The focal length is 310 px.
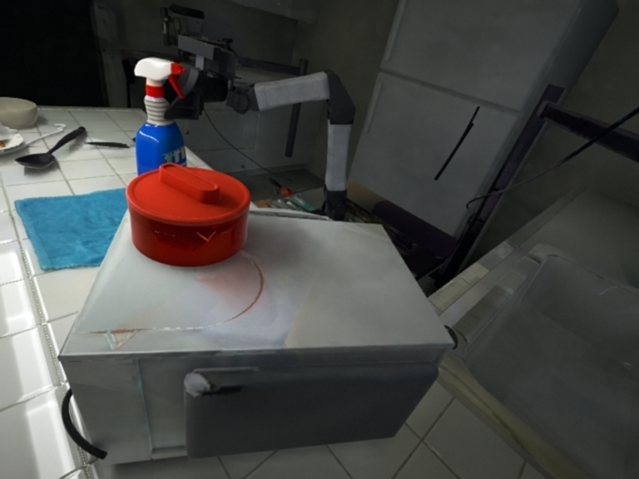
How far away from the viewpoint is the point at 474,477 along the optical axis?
15.79 inches

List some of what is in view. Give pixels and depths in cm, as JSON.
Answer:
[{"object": "black serving spoon", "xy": [45, 158], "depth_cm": 79.5}, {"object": "red lidded container", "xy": [210, 205], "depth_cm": 31.7}, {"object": "toaster oven", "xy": [341, 305], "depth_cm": 32.1}]

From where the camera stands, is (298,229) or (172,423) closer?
(172,423)

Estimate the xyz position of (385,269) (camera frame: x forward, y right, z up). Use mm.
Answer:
(391, 82, -37)

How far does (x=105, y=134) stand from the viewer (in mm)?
1017

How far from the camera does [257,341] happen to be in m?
0.264

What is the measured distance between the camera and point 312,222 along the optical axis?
44.6 cm

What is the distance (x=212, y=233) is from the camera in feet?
1.005

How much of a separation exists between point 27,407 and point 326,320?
0.366 m

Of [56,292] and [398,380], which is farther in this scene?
[56,292]

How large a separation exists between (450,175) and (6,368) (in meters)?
1.812

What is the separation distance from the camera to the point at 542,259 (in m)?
0.942

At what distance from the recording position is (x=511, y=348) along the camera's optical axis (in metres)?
0.896

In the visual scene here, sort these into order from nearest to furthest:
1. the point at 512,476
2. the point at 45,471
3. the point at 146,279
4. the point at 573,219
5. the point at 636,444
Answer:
the point at 146,279 → the point at 45,471 → the point at 512,476 → the point at 636,444 → the point at 573,219

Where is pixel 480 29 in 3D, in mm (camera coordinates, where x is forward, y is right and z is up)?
(1460, 749, 978)

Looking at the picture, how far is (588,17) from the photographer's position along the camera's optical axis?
1354 millimetres

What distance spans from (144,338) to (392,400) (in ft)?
0.778

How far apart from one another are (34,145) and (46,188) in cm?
25.8
